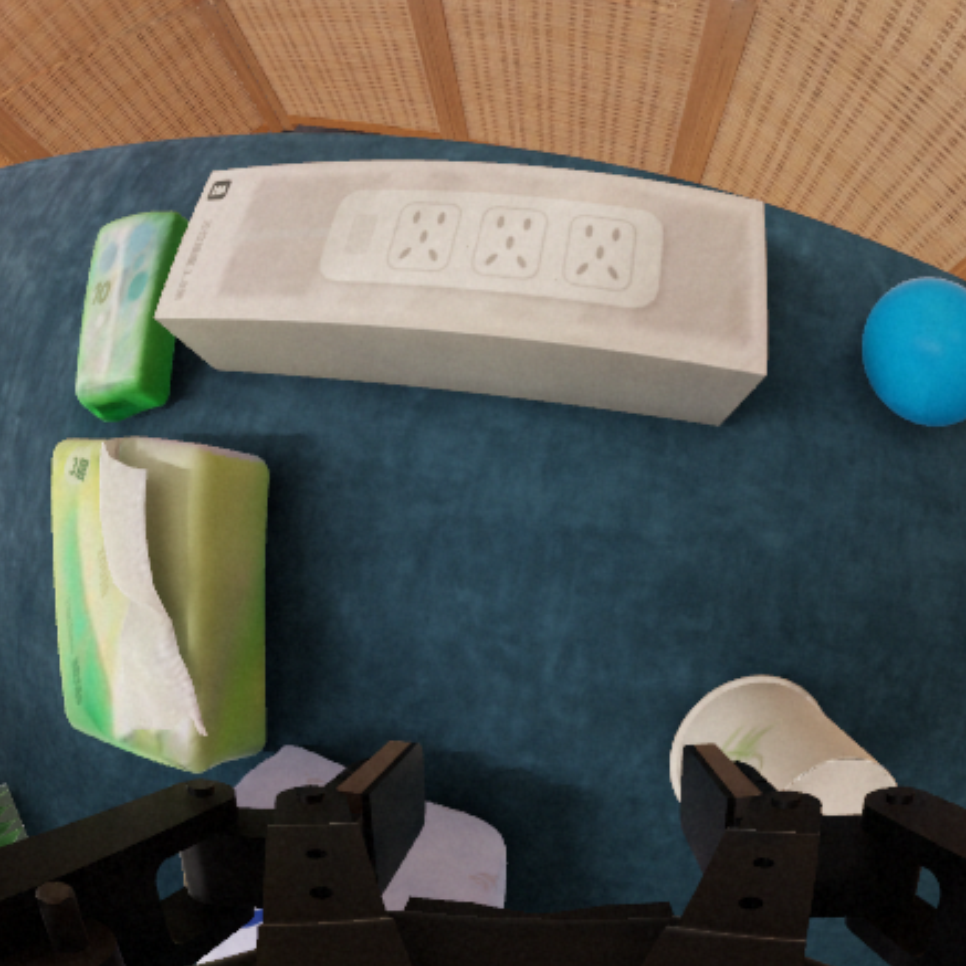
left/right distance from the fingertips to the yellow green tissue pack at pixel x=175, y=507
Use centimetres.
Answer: 14.5 centimetres left
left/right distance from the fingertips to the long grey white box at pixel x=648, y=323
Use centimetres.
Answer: 3.2 centimetres right
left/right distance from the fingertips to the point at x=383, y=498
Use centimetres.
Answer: 7.6 centimetres left
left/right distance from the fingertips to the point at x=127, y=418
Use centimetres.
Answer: 23.5 centimetres left
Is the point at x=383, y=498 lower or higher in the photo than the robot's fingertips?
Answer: higher
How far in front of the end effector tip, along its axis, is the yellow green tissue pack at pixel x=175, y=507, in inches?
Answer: 2.2 inches
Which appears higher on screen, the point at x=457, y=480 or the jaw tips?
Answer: the point at x=457, y=480
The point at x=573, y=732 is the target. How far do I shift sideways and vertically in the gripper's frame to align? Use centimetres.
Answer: 0.6 centimetres right; 1.8 centimetres down
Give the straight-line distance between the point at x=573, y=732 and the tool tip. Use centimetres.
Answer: 11.5 centimetres
